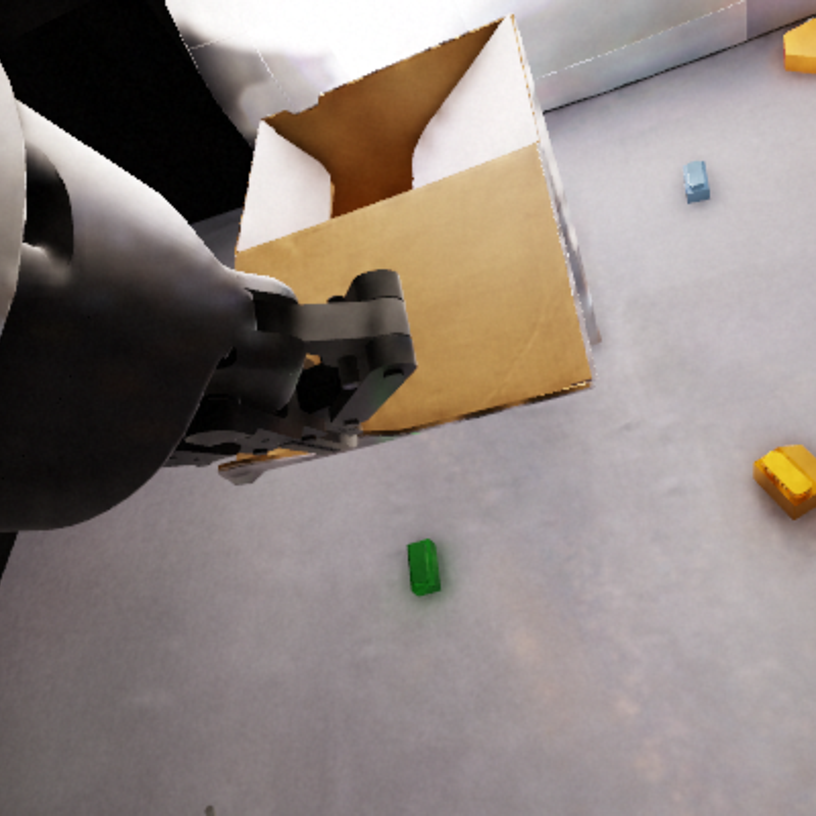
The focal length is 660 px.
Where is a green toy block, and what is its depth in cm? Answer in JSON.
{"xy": [427, 582], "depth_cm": 40.2}
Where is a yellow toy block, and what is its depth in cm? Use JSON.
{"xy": [776, 472], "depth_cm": 34.9}
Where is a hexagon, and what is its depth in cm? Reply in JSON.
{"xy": [808, 41], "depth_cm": 52.1}
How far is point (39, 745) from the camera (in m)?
0.458
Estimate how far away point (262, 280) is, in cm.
14.3
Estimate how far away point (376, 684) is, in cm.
39.3
